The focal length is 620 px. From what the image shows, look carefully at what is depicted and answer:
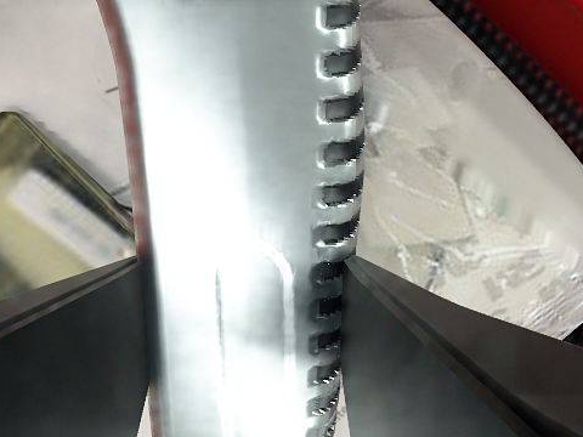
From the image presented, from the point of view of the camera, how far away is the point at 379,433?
6.2cm

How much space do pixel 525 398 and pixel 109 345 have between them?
0.051 meters

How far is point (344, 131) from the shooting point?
0.083 metres

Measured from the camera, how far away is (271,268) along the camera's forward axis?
3.39 inches

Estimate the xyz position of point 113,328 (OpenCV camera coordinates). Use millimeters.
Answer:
(-21, 13, 71)

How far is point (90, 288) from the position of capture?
0.065 metres

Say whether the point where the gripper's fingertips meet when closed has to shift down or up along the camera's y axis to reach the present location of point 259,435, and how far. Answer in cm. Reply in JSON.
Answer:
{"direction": "down", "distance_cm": 2.3}

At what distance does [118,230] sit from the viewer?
13.3 cm

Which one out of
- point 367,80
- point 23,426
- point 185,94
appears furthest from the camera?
point 367,80

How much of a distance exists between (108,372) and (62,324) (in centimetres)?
1.6

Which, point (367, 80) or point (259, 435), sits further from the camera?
point (367, 80)

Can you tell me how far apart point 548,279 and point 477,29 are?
0.193 ft

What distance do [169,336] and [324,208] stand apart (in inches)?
1.12

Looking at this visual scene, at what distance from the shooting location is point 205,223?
8.3cm

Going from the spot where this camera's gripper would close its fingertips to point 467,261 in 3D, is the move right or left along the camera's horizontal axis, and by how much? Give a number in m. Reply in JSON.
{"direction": "right", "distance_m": 0.046}

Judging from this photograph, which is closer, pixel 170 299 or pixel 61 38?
pixel 170 299

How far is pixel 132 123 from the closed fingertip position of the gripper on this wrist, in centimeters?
3.0

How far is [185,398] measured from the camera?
0.090 meters

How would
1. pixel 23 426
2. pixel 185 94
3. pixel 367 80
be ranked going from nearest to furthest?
pixel 23 426, pixel 185 94, pixel 367 80

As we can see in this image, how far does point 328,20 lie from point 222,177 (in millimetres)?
24

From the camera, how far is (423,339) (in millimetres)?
45

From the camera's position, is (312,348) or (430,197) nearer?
(312,348)

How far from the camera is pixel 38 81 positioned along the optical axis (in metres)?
0.132

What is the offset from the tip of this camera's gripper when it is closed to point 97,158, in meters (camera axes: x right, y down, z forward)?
(-0.036, -0.023, 0.044)

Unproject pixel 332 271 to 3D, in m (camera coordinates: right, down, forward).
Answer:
(0.006, 0.008, 0.089)

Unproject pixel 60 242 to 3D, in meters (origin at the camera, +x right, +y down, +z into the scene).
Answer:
(-0.050, 0.005, 0.133)
